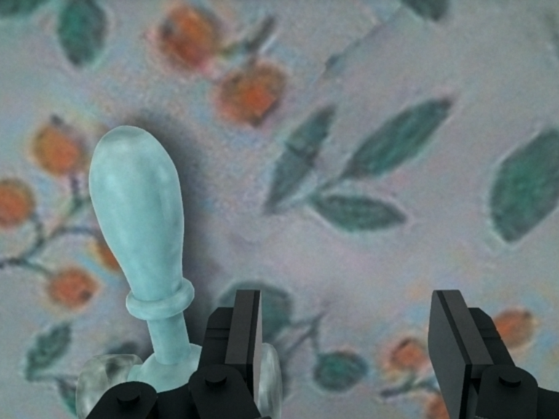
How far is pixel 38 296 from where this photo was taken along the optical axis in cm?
28.6

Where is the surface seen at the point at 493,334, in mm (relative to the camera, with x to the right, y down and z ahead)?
(55, 32, 179)

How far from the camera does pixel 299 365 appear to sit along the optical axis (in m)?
0.299

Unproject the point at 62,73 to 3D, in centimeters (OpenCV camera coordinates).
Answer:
(-7.7, -4.8, 24.8)

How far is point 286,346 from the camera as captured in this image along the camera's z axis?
0.295m

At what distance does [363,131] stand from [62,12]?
0.372 feet

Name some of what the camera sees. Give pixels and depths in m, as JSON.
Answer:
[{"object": "pale turquoise toy hammer", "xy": [130, 196], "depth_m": 0.233}]

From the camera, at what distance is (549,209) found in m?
0.268

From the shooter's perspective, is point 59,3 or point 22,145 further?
point 22,145

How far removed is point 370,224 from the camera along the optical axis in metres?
0.271

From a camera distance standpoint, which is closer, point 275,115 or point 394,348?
point 275,115

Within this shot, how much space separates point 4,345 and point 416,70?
20.3 centimetres

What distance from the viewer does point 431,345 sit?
198 millimetres

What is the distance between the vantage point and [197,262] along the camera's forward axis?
279mm

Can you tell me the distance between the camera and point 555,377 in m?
0.300

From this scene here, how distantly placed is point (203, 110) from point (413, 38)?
7.9cm

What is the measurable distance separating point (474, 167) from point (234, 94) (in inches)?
3.68

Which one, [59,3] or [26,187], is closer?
[59,3]
